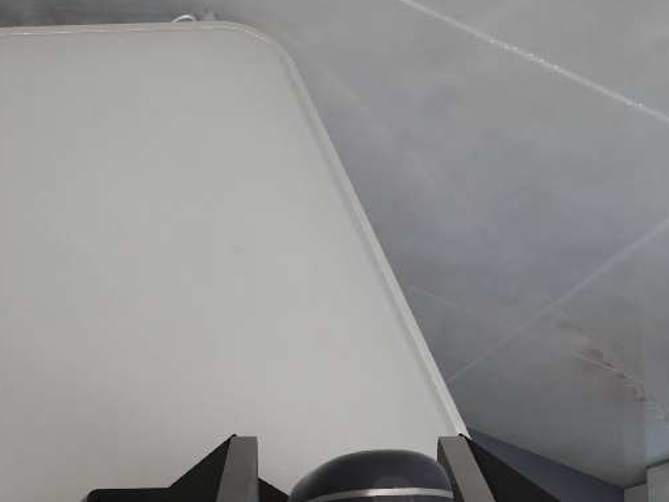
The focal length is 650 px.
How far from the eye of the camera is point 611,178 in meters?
0.702

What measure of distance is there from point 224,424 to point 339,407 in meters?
0.082

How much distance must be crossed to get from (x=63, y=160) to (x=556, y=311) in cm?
68.5

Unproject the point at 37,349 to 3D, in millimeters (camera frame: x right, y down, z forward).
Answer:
(-189, 63, 406)

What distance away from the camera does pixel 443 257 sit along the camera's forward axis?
877 millimetres

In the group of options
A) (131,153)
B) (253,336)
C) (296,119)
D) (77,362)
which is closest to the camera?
(77,362)

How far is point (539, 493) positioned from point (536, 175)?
632 mm

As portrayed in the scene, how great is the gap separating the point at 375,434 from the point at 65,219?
0.876ft

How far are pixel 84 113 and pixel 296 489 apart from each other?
1.459 feet

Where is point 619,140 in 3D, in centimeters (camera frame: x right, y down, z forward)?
(28.4, -11.0, 66.1)

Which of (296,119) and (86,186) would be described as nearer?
(86,186)

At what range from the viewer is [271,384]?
1.464ft

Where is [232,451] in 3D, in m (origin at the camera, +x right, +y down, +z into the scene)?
(-0.023, 0.045, 0.145)

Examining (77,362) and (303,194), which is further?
(303,194)

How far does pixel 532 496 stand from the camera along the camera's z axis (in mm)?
131

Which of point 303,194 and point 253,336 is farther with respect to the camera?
point 303,194

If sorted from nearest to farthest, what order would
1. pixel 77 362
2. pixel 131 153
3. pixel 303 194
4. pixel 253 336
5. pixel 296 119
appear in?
pixel 77 362 → pixel 253 336 → pixel 131 153 → pixel 303 194 → pixel 296 119

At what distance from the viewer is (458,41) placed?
614 mm

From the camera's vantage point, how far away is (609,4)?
0.554 metres

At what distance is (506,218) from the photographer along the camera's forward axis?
788 millimetres

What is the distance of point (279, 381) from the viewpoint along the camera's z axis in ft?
1.474

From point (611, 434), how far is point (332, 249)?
864 mm

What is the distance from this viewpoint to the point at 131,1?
2.182 feet
